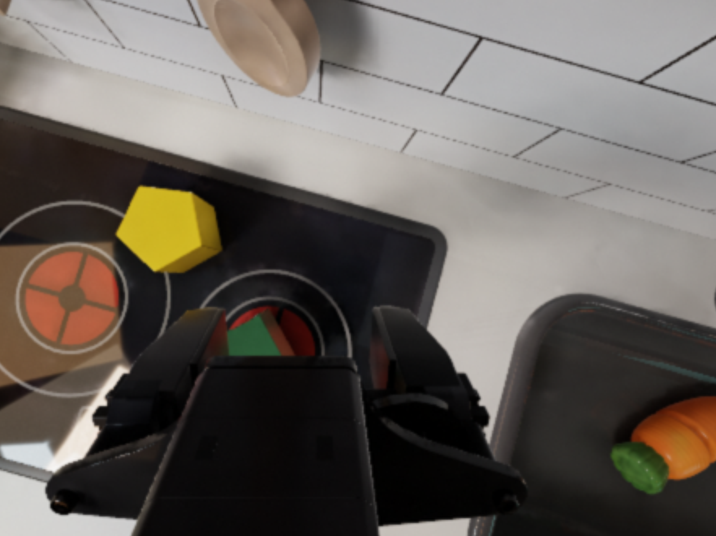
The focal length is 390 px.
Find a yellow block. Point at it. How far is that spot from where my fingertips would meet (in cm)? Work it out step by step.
Where the fingertips would meet: at (300, 330), depth ≈ 14.2 cm
Yellow block: at (189, 241), depth ≈ 17.9 cm
Ahead = object depth − fingertip depth = 17.9 − 14.2 = 3.7 cm
Right of the fingertips ≈ -5.3 cm
Down from the fingertips ≈ -3.3 cm
Straight-line distance = √(ahead² + right² + down²) = √(3.7² + (-5.3)² + (-3.3)²) = 7.3 cm
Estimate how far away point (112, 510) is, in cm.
8.5
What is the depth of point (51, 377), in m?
0.215
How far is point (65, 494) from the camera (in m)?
0.081
